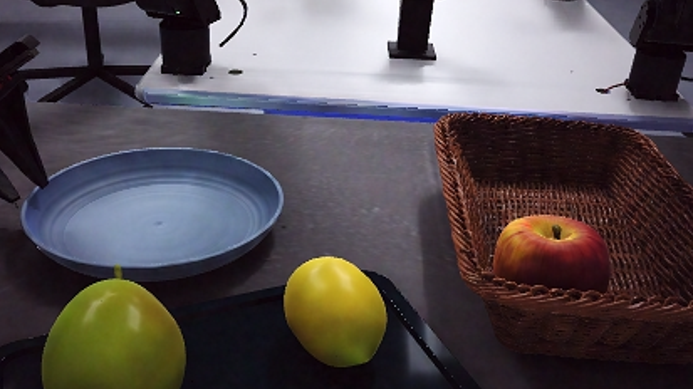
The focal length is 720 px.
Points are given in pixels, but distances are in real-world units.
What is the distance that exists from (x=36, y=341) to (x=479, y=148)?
0.402 m

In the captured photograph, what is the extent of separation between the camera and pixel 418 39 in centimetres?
99.2

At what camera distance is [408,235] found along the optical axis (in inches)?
23.57

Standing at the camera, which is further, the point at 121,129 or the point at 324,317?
the point at 121,129

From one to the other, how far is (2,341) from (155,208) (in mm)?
178

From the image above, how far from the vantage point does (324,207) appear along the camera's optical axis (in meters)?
0.635

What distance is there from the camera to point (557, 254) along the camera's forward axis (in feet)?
1.435

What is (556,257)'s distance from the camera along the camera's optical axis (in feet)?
1.432

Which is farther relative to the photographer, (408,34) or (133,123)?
(408,34)

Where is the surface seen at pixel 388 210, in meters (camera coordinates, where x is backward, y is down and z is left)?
(-0.635, 0.014, -0.037)

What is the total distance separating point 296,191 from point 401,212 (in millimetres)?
99

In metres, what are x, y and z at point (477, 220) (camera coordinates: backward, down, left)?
(-0.557, 0.020, -0.101)

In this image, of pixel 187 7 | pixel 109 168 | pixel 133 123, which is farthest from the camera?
pixel 187 7

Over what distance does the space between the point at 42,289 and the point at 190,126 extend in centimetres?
30.6

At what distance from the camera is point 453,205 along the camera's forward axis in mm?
516

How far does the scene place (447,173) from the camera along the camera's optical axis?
0.560 meters

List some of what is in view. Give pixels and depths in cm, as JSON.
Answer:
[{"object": "yellow lemon", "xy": [323, 292], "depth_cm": 42.2}, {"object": "blue plate", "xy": [76, 227], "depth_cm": 57.8}, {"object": "brown basket", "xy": [598, 166], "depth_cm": 66.1}, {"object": "green fruit", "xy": [119, 344], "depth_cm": 35.7}]

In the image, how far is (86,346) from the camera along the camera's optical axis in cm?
35.5
